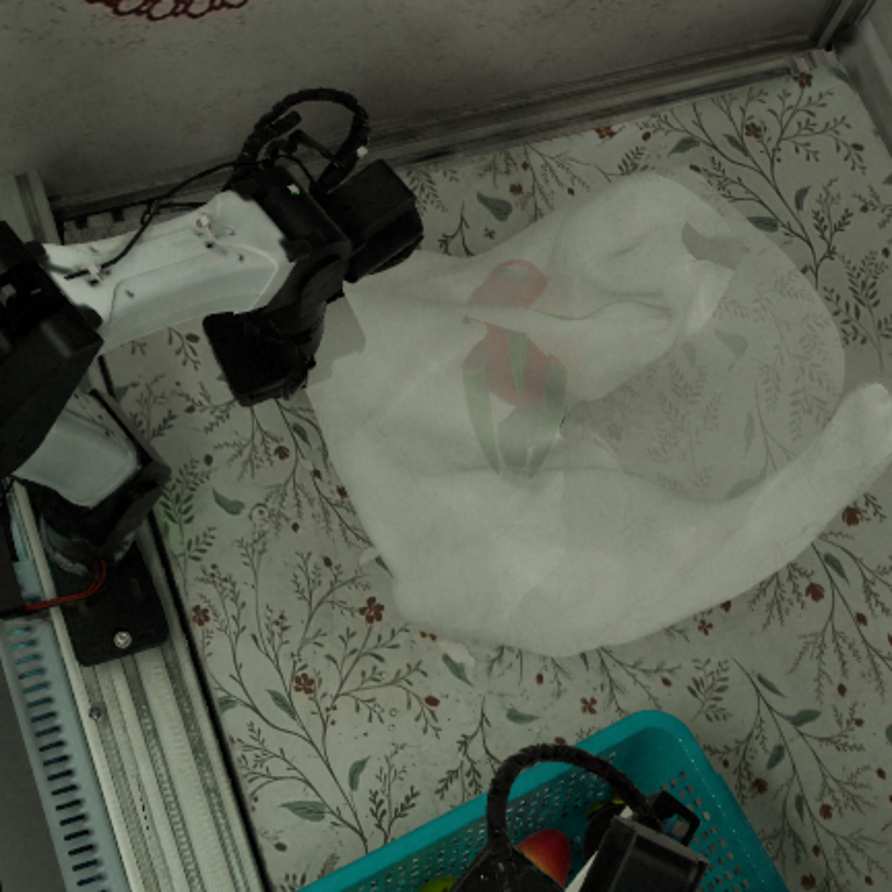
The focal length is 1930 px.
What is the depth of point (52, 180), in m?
1.58
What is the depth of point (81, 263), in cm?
106.9
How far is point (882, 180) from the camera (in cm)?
167.9
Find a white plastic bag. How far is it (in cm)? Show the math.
Location: (461, 529)
Endpoints: (359, 520), (827, 310)
Span in the image = √((827 - 359)² + (520 - 310)²) = 513 px
Real span ≈ 36.3 cm
Depth = focal length · real span / span in the image = 1930 · 36.3 / 513 = 136.6 cm
